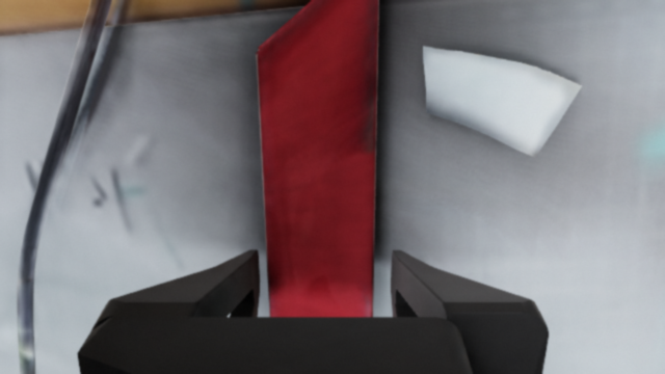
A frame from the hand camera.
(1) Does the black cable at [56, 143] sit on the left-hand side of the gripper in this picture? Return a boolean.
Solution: True
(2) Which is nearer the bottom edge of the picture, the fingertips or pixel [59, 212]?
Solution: The fingertips
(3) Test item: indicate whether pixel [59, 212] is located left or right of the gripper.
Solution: left
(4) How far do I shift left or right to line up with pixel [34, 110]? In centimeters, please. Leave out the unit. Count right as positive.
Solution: -9.1
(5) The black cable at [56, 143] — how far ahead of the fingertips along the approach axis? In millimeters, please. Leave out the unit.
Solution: 12
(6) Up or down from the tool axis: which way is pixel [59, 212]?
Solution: up
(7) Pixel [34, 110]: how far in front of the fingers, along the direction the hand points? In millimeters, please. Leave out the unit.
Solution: 16
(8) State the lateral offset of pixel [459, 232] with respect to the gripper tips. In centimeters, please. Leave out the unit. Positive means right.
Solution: +4.3
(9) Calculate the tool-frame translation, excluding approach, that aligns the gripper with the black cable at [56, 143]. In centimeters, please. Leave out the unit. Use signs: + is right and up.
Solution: [-8.4, +3.8]
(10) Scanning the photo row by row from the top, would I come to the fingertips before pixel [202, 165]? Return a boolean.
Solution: False
